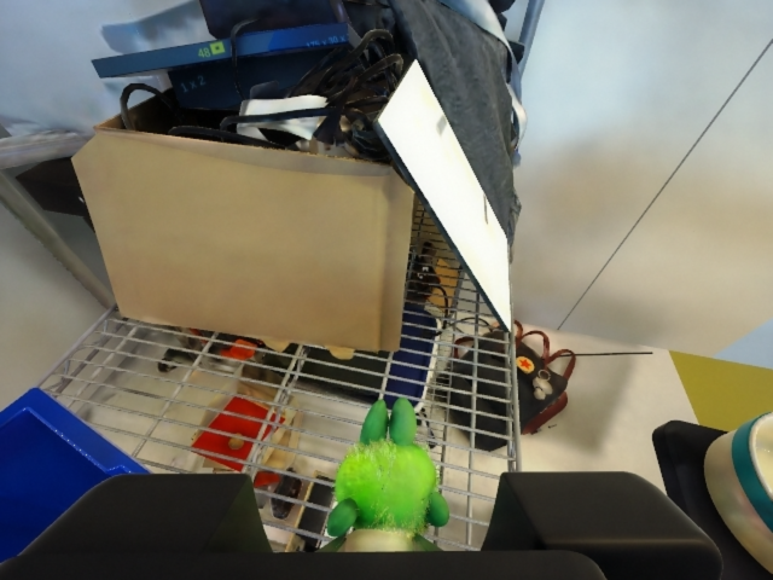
How should I move — left/right, up/down — so the gripper aims at the white board near 418,156? Answer: The move is 0.037 m right and 0.186 m up.
You're trying to reach the cardboard box near 176,247. Move left or right? Answer: I'm going with left.
For the tool to point directly at the cardboard box near 176,247, does it move up or down in the camera picture? Answer: Up.
How far ahead, along the approach direction, is the cardboard box near 176,247 from the gripper fingers? Answer: That'd be 0.276 m.
What's the approach distance from the fingertips to the white board near 418,156? Answer: Around 0.230 m forward.
